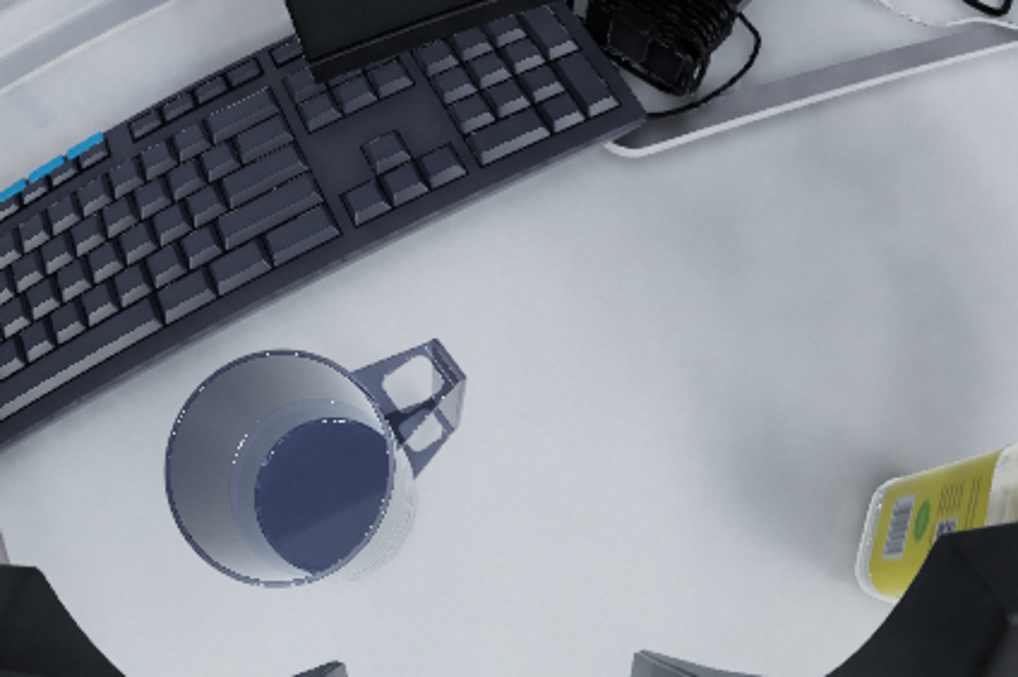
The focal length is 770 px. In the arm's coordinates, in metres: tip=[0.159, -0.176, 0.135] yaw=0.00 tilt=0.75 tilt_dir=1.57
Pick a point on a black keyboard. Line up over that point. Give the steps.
Black keyboard: pixel (222, 186)
Going straight down, the gripper lands at: (488, 626)
Error right in the picture ≈ -0.116 m
Error up in the picture ≈ 0.197 m
Picture right, in the arm's axes = (cos(yaw), sin(yaw)) = (cos(0.00), sin(0.00)) = (1.000, 0.000)
Picture up, in the arm's axes = (-sin(yaw), cos(yaw)) = (0.000, 1.000)
Move = error right × picture right + error up × picture up = -0.116 × (1.000, 0.000) + 0.197 × (0.000, 1.000) = (-0.116, 0.197) m
Goal = tip + move = (0.159, -0.176) + (-0.116, 0.197) = (0.043, 0.021) m
Length of the move = √((-0.116)² + 0.197²) = 0.229 m
Lined up already (within 0.02 m)? 0.229 ≥ 0.02, so no
